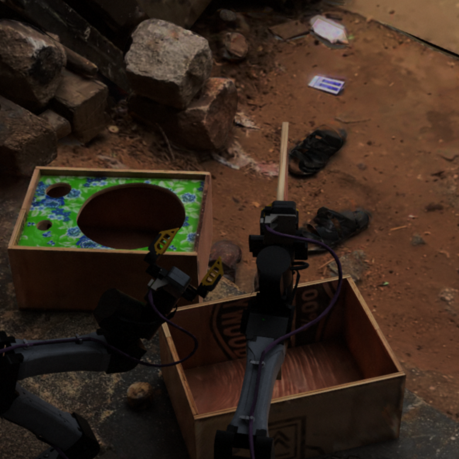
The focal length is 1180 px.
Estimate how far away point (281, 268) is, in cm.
192.6
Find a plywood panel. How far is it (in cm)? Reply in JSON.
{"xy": [283, 194], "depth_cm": 207.5}
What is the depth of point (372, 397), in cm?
235.6
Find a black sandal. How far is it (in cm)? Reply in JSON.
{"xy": [319, 223], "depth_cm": 342.7}
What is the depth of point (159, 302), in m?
2.161
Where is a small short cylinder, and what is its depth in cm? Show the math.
Location: (142, 396)
Edges: (140, 381), (140, 409)
Apparent size = 409 - 381 = 28 px
Physical size ≈ 6.0 cm
Distance from the camera = focal length · physical size / apparent size = 1180 · 6.0 / 28 = 252.9 cm
